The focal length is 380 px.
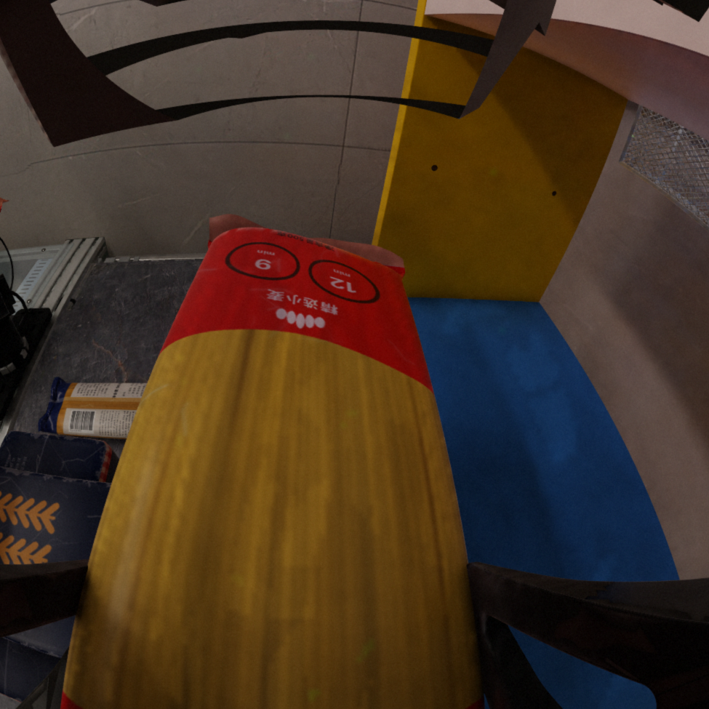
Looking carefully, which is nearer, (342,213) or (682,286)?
(682,286)

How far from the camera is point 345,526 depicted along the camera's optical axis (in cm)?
7.0

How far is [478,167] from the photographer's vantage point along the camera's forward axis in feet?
0.87

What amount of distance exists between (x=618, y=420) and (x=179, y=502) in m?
0.51

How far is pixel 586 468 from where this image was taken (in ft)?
0.83

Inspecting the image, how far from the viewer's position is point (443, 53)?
192 mm

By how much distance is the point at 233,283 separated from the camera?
0.12m

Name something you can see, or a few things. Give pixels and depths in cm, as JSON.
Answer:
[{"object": "wire mesh basket", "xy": [707, 225], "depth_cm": 18.7}, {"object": "red pasta bag", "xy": [342, 566], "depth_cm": 6.4}]

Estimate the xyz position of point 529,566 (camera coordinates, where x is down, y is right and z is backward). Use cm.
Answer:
(13.5, 11.4, -19.7)

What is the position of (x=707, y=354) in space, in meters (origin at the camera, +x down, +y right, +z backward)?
(0.007, 0.373, -0.273)

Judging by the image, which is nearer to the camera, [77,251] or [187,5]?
[187,5]

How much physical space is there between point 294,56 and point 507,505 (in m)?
0.61

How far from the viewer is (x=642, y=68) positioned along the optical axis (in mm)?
89

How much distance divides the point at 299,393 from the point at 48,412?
1.312ft

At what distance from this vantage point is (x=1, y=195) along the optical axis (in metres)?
0.44

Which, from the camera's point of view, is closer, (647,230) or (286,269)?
(286,269)

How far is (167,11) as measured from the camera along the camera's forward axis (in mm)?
326

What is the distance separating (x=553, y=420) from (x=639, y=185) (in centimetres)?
31.9
